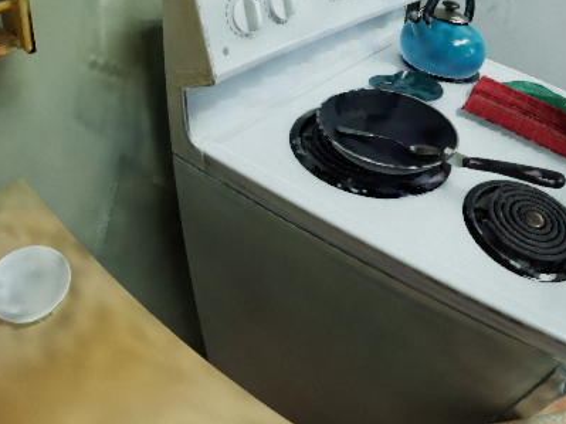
Prompt: From the white disc at <27, 274>, how far is the black frying pan at <403, 115>? (in millimeters)
Response: Around 569 mm, point to point.

Prompt: Is the white disc at <27, 274> set back farther from the camera than the black frying pan at <403, 115>? Reply YES or NO.
Response: NO

Prompt: How much depth separates the stove knob at <251, 20> from the blue kettle at <460, 47>? (in millimeters)
Response: 259 mm, approximately.

Prompt: Would you say the red cloth at <559, 125> sits under 400 mm away from the camera? Reply YES or NO.
Response: NO

Prompt: camera to the surface at <475, 21> distance pls
(in millimeters)
Response: 1044 mm or so.

Prompt: depth of the surface at <518, 40>
(in millimeters)
Response: About 992 mm from the camera.

Prompt: Quick one: depth of the surface at <77, 383>? (in millimeters)
Response: It's about 307 mm away.

